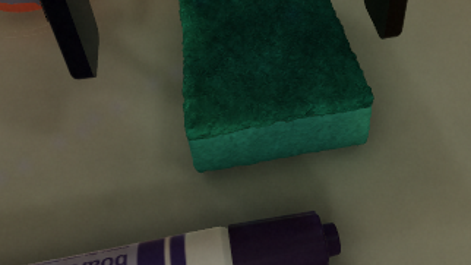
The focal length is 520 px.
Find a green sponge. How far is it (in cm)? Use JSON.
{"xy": [268, 47], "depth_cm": 17.6}
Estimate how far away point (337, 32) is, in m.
0.181
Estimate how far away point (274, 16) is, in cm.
19.0
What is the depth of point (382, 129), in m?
0.179
